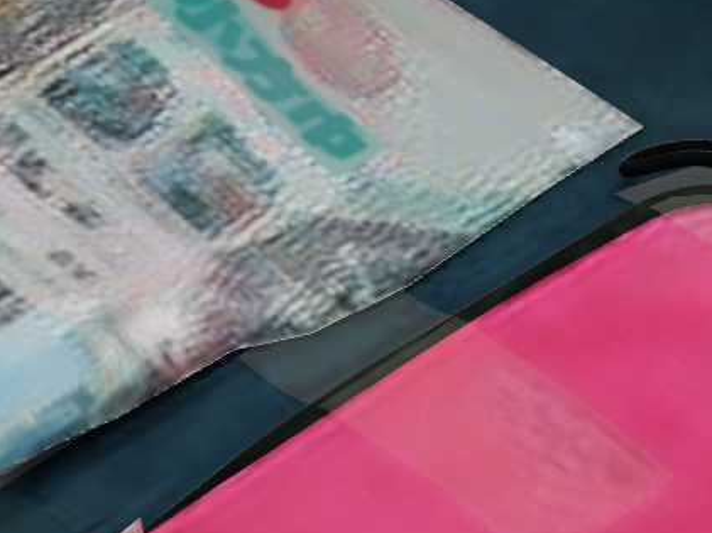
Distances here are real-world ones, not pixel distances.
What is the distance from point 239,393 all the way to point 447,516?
8.1cm

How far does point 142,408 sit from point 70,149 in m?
0.097

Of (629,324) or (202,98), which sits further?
(202,98)

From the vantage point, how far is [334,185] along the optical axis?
1.145m

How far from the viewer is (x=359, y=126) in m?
1.166

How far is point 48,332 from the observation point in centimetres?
107.3

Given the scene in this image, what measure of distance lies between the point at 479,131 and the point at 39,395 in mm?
181

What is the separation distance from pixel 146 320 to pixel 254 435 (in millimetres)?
47

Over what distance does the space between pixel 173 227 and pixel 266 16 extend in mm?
100

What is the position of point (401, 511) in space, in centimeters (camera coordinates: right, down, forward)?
(1.2, 6.7, 104.3)

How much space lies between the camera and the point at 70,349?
3.506 ft

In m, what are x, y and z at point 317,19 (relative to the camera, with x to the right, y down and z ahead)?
(-0.012, -0.078, 1.199)

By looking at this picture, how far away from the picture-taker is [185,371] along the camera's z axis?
1.088 meters

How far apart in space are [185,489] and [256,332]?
61 mm

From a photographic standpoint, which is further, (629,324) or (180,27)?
(180,27)

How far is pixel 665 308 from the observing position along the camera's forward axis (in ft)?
3.606

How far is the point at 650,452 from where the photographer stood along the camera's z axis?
106.2 cm

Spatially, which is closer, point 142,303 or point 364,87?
point 142,303

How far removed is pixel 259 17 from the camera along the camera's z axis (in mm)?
1191

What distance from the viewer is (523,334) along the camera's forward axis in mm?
1096

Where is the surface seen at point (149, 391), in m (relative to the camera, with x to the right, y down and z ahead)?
(-0.058, 0.035, 1.080)
